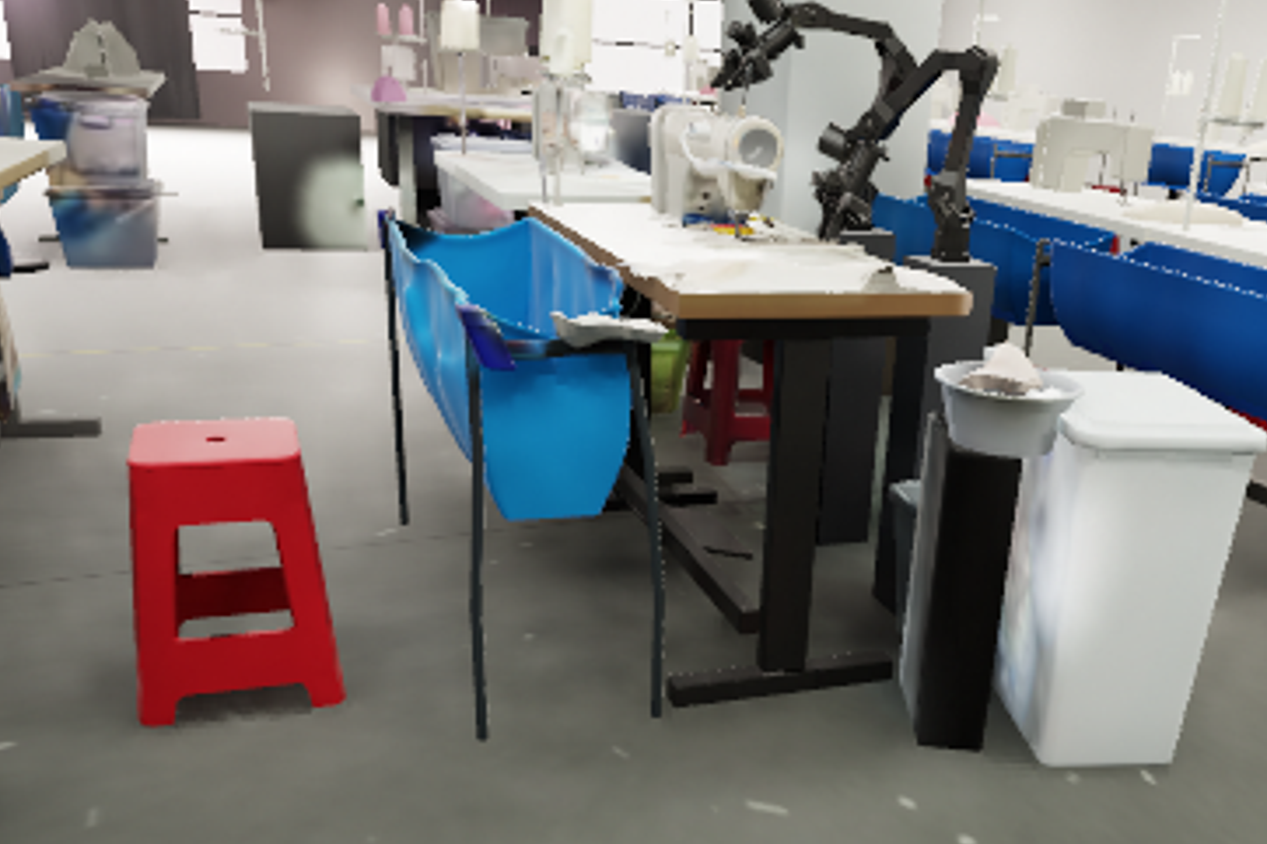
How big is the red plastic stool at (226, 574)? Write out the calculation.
True size ≈ 48.4 cm
Endpoints: (210, 420), (239, 689)
Size in pixels = √((239 - 210)² + (689 - 420)²) = 271 px
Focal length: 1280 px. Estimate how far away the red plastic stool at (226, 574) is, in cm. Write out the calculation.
Distance from the camera = focal length · true size / size in pixels = 1280 · 48.4 / 271 = 228.6 cm
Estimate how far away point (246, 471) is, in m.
2.15
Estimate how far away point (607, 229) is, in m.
2.72
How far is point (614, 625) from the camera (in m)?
2.73
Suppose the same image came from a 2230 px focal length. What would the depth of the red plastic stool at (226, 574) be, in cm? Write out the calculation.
Distance from the camera = focal length · true size / size in pixels = 2230 · 48.4 / 271 = 398.3 cm
